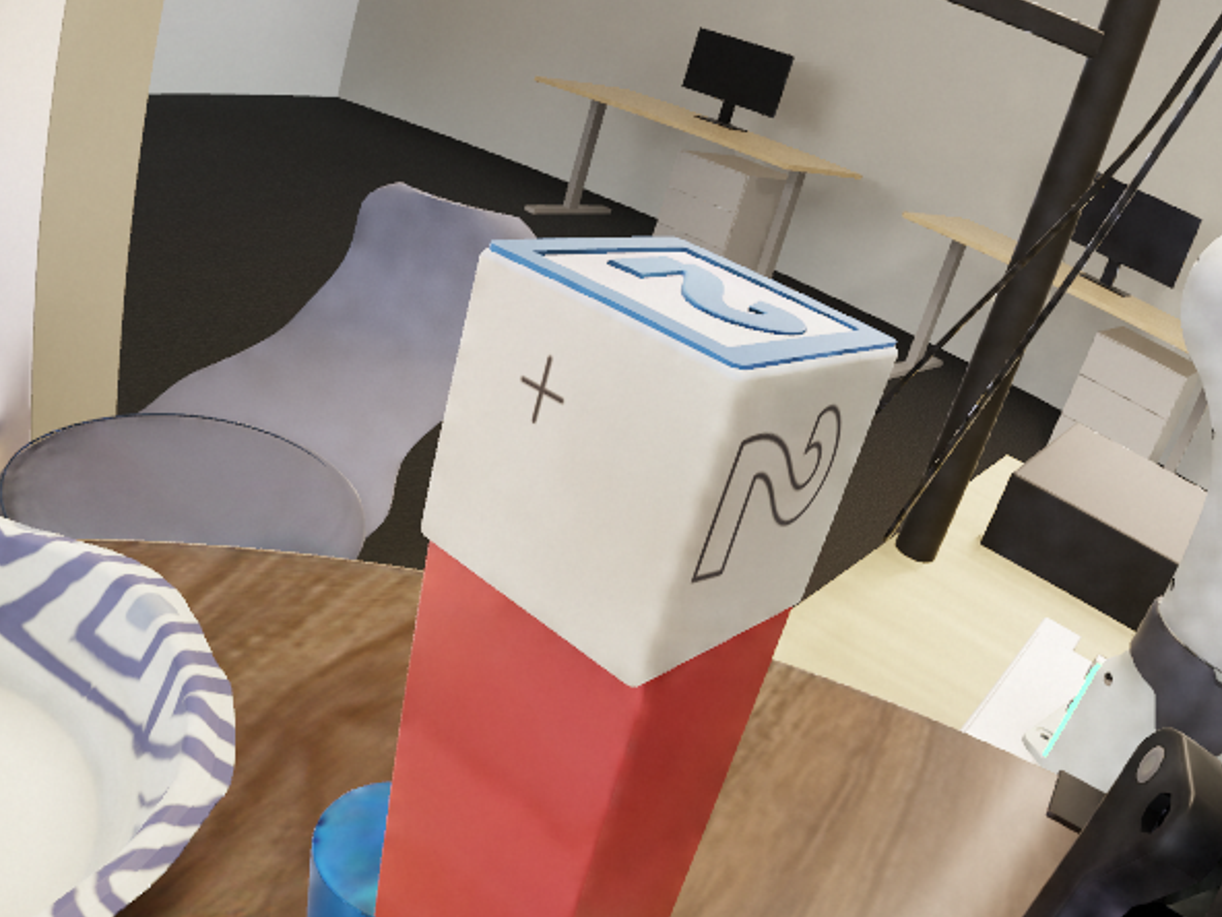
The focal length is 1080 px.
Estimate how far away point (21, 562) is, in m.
0.220
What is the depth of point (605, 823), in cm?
10.7
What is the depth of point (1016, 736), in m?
0.727
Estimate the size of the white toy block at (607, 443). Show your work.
Physical span ≈ 4.0 cm
Endpoints: (452, 381), (827, 531)
Span in the image = √((827 - 452)² + (531 - 381)²) = 404 px
